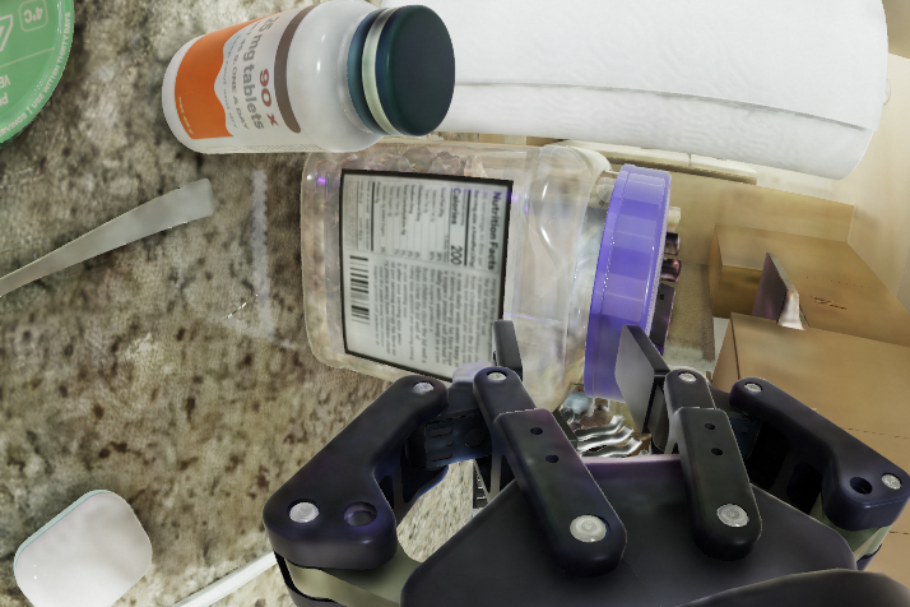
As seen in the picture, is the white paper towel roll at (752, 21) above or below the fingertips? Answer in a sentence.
In the picture, the white paper towel roll at (752, 21) is above the fingertips.
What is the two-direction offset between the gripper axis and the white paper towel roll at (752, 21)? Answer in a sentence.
It's 0.100 metres to the right and 0.135 metres up.
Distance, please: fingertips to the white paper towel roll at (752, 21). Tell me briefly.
Around 0.180 metres to the white paper towel roll.
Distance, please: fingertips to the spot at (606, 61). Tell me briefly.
Around 0.149 metres to the spot at (606, 61).
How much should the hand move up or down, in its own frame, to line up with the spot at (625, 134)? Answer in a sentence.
In the end effector's frame, the vertical correction needed to align with the spot at (625, 134) is 0.071 metres up.
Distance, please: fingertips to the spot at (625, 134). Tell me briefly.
Around 0.158 metres to the spot at (625, 134).
